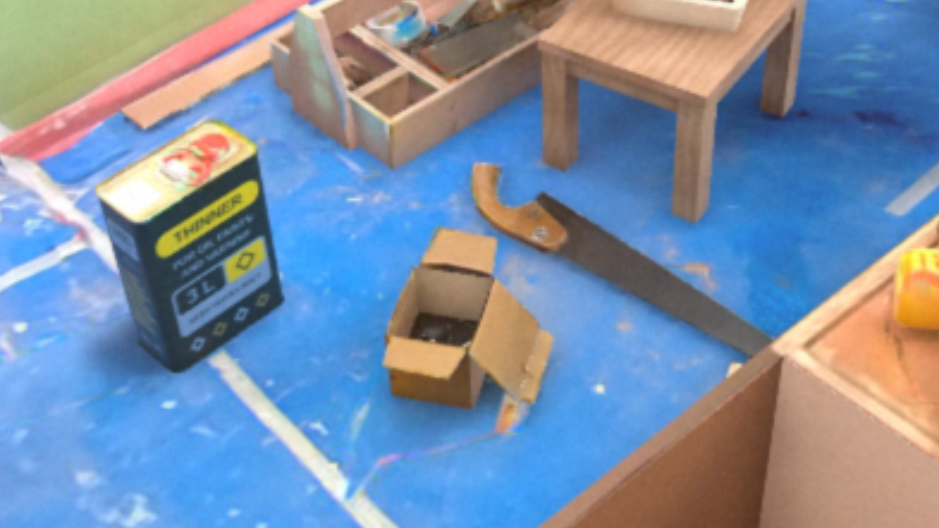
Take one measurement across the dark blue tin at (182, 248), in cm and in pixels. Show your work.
Real size ≈ 17.6 cm
Edge pixels: (117, 267), (269, 225)
Size in pixels = √((269 - 117)² + (267 - 225)²) = 158 px
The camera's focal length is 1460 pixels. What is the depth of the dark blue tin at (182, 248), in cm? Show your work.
Distance from the camera = focal length · real size / size in pixels = 1460 · 17.6 / 158 = 162.6 cm
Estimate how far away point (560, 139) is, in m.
1.88
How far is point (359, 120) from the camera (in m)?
1.94
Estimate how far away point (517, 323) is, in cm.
162.6
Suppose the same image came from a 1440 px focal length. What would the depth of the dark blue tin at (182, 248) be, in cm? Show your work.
Distance from the camera = focal length · real size / size in pixels = 1440 · 17.6 / 158 = 160.4 cm
